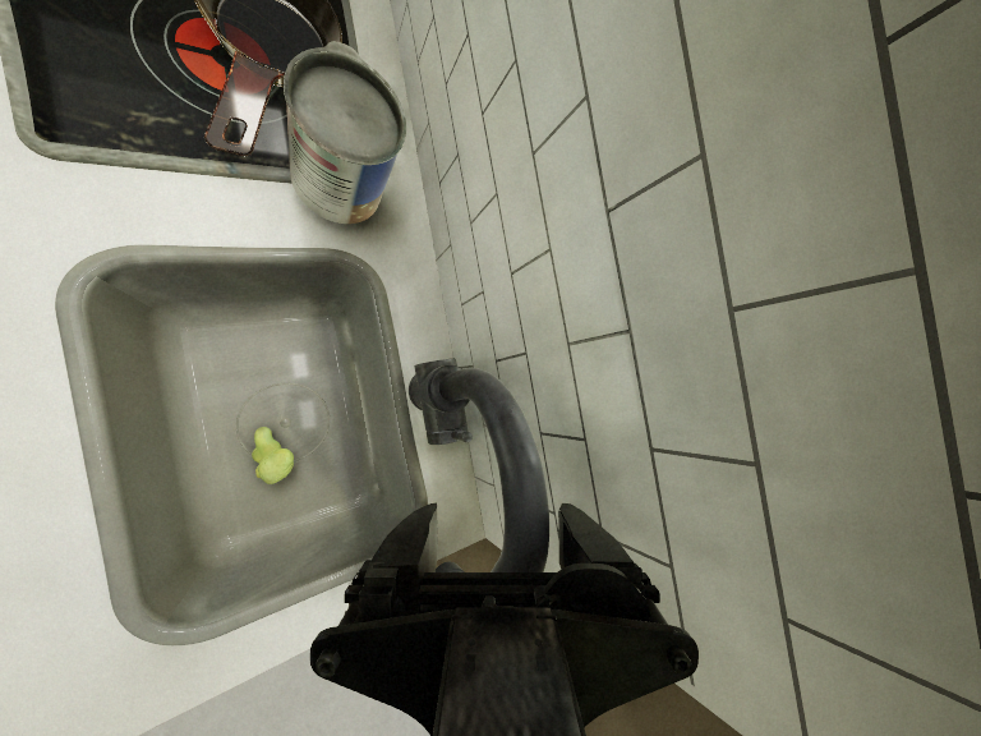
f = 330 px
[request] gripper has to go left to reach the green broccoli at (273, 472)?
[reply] Yep.
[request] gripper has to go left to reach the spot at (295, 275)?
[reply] Yep.
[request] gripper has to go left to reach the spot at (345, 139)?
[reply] Yep.
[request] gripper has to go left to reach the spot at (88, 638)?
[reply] Yep.
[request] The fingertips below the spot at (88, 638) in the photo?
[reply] Nope.
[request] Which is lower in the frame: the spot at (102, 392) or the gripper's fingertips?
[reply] The gripper's fingertips.
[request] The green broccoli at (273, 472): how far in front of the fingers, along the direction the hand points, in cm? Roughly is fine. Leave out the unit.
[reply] 10
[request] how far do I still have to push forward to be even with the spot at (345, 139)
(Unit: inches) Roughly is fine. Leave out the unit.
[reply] 2
